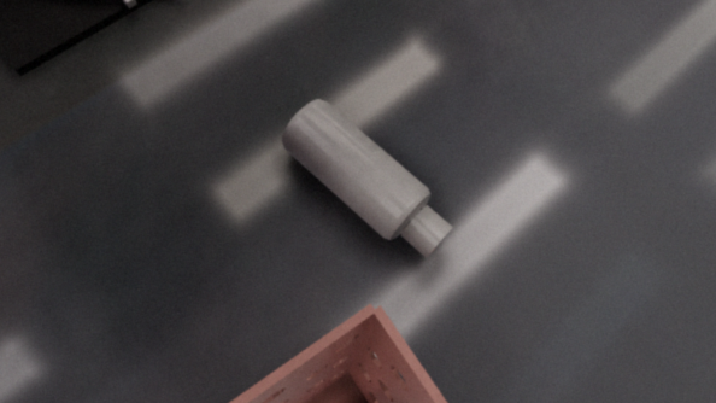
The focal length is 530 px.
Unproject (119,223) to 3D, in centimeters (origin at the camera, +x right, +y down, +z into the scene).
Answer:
(-10.9, 1.0, 24.4)

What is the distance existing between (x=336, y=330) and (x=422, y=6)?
0.21 meters

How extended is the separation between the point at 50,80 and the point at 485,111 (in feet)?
0.73

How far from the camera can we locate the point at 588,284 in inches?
9.88

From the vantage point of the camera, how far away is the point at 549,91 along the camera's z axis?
0.938ft

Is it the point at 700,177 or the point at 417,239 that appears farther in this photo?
the point at 700,177

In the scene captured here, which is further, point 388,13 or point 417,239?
point 388,13

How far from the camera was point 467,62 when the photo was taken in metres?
0.29

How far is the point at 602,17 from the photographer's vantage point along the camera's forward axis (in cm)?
30.6

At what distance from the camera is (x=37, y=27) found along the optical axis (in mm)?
270

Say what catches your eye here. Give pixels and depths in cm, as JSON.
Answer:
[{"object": "white bottle", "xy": [352, 163], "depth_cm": 23.0}]

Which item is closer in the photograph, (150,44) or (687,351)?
(687,351)

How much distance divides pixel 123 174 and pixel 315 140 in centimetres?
9.5

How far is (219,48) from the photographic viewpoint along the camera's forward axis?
0.28m

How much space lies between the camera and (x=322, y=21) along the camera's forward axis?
291 millimetres

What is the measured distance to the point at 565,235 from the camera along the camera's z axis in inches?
10.17

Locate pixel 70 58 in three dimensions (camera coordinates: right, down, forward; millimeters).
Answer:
(-147, -73, 271)

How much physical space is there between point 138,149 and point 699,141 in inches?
11.41
